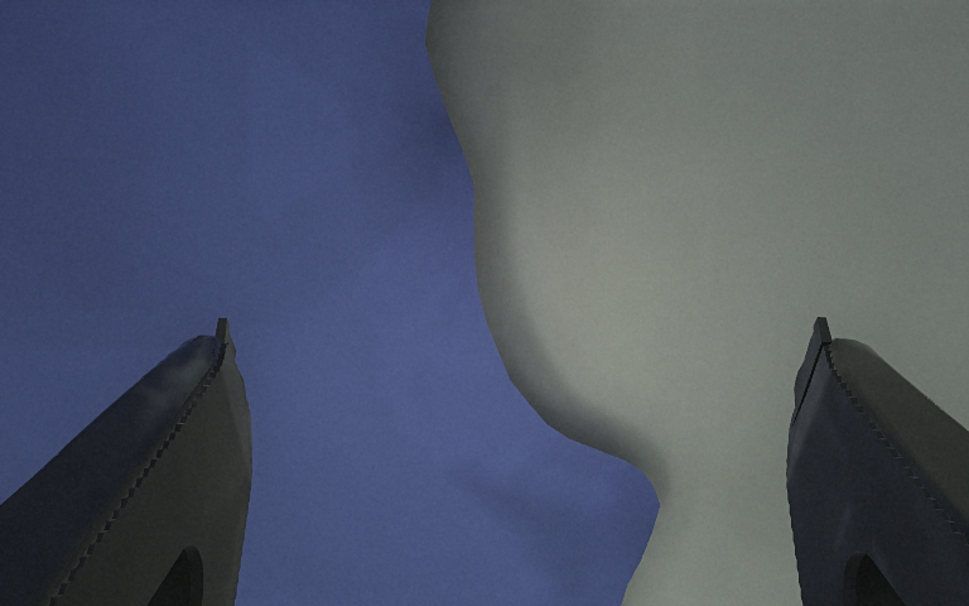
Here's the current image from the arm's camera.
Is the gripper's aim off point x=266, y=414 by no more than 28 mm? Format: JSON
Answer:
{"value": false}
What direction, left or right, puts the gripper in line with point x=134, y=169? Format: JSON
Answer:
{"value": "left"}
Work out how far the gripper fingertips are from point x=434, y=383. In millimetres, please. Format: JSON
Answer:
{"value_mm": 52}
